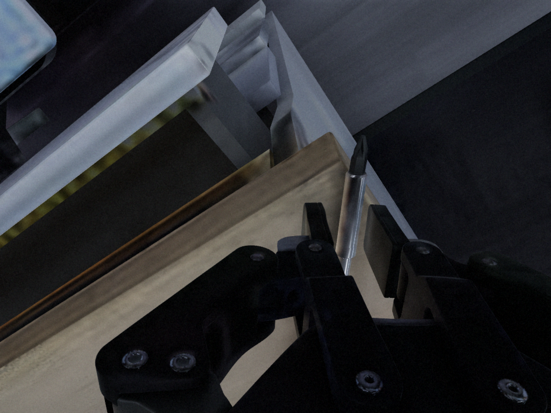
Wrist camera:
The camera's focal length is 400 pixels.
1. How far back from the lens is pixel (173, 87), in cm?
It's 20.6 centimetres away.
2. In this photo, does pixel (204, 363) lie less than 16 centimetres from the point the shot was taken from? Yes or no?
Yes.
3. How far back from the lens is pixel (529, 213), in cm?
Its depth is about 126.8 centimetres.
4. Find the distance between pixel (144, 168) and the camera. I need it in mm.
I'd say 351 millimetres.
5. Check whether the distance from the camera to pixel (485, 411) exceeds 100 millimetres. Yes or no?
No.
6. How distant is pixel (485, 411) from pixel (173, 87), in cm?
About 19.0 centimetres, straight-line.
